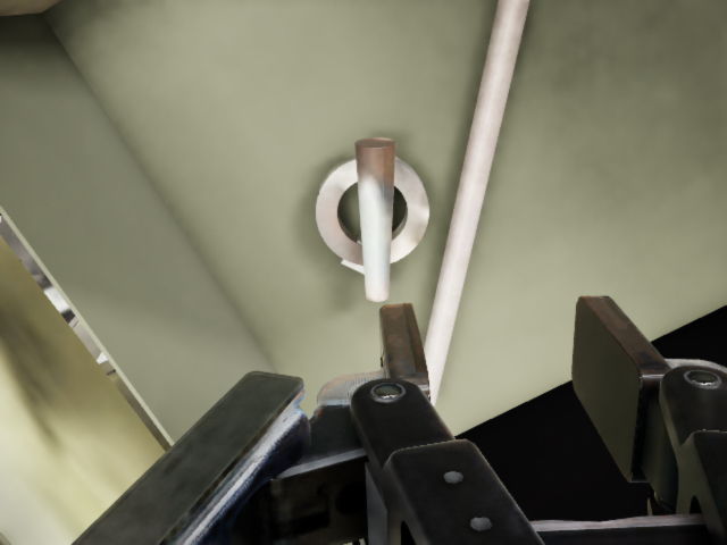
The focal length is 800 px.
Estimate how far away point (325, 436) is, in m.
0.123
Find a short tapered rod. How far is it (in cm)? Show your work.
Position in the image: (373, 158)
Endpoints: (375, 137), (375, 301)
Span in pixels = 301 - 137 = 164 px
Physical span ≈ 9.5 cm
Depth = focal length × physical span / span in pixels = 800 × 9.5 / 164 = 46.3 cm
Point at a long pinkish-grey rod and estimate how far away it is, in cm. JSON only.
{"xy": [469, 216], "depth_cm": 46.4}
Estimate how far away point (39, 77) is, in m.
0.397
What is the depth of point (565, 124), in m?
0.466
